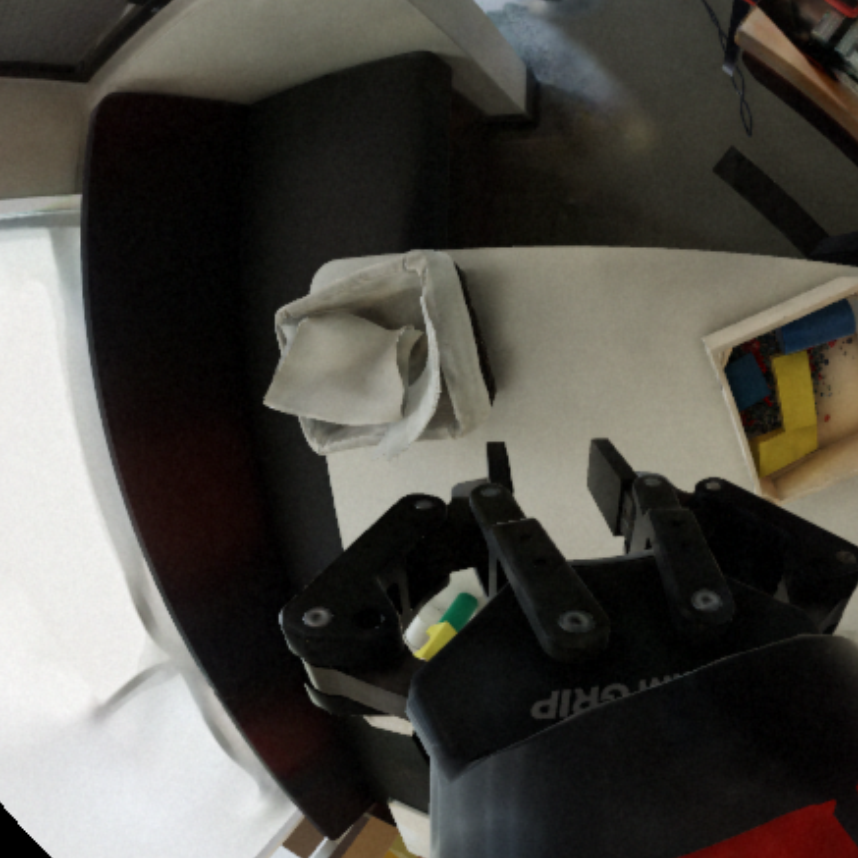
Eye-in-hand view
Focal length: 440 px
Find the left/right offset of the yellow block at (800,385) relative to the tips of the gripper. Round it.
Answer: Right 22 centimetres.
Robot hand: nearer to the wooden box at (857,401) or to the paper towel at (328,377)?
Answer: The paper towel.
Could you tell me the side and height adjustment to line the gripper up with the surface at (794,326)? Round it.
Answer: Right 20 centimetres and up 5 centimetres.
Side of the surface at (350,452) with respect to the end effector: left or right?
Answer: Left.
Does the direction the gripper faces take it within 4.5 centimetres of the surface at (482,281)?
Answer: Nope.
